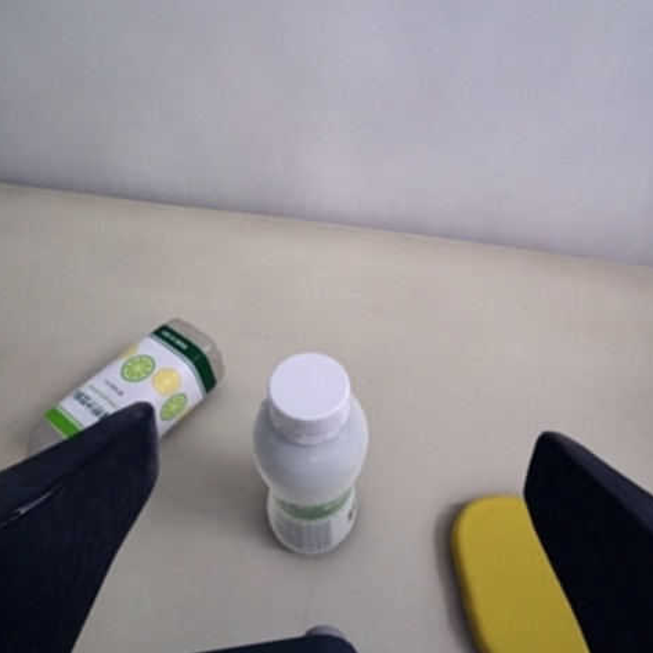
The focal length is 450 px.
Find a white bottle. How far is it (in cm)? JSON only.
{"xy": [307, 526], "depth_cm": 28.5}
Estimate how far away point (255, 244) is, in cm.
54.6
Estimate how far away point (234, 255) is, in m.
0.531
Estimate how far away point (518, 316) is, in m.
0.490
